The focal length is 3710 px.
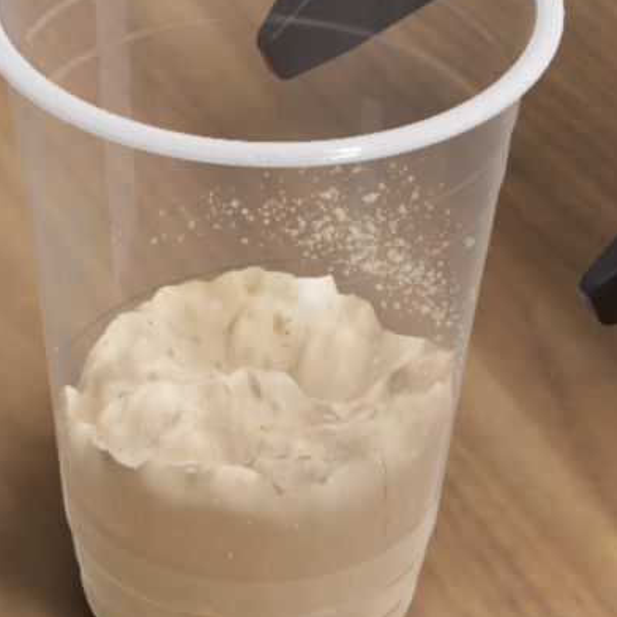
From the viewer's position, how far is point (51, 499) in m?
0.69

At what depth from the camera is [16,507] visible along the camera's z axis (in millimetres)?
683

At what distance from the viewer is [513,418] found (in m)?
0.71

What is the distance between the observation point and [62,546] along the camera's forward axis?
2.213 feet
